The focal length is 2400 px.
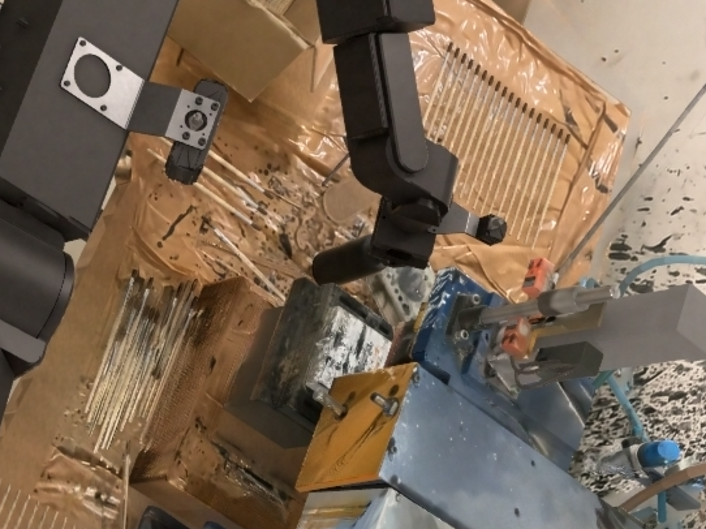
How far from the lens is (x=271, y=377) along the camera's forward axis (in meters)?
2.551

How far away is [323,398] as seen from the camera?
7.771 feet

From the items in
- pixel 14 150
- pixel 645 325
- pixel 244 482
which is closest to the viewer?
pixel 14 150

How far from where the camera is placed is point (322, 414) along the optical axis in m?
2.412

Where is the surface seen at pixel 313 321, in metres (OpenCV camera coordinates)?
(-0.043, 0.061, 2.581)

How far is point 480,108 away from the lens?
3056mm

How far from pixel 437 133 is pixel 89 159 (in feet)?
3.094

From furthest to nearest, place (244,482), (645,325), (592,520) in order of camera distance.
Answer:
(244,482) > (592,520) > (645,325)

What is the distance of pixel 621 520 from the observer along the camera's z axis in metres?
2.496

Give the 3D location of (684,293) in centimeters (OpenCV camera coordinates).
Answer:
(30.7, 2.7, 222.2)

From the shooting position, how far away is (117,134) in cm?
214.5

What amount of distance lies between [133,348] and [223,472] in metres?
0.170

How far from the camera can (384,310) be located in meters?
2.892

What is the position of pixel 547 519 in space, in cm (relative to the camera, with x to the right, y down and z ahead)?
(19.7, 25.8, 242.5)

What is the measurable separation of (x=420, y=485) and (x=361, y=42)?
491 mm

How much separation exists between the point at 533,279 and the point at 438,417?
16.5cm

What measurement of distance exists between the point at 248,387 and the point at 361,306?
0.498ft

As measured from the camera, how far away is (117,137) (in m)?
2.145

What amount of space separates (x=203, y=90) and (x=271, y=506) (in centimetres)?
65.1

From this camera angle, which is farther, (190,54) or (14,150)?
(190,54)

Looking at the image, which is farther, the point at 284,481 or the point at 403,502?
the point at 284,481

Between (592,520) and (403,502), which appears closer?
(403,502)

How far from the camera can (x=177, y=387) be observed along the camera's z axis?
2.651 m
